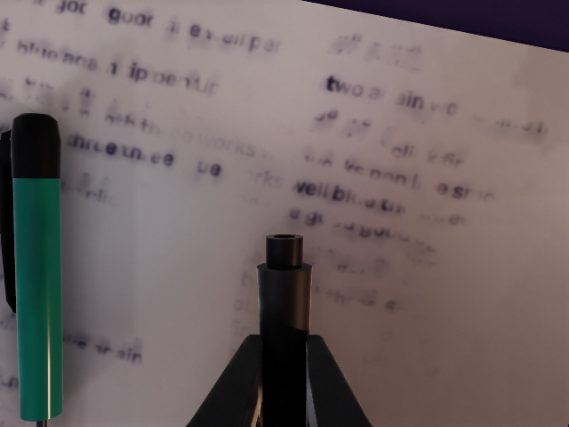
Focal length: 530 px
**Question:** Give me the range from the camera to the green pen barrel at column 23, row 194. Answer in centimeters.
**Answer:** 13.4

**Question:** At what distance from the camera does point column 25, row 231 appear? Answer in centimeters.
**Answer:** 13.5

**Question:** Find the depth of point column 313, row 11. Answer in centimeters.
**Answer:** 14.0

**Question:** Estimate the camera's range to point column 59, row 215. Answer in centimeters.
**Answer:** 14.0

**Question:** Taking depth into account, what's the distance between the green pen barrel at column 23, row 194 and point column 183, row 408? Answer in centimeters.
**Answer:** 7.2

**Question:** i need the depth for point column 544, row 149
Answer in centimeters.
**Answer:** 14.0

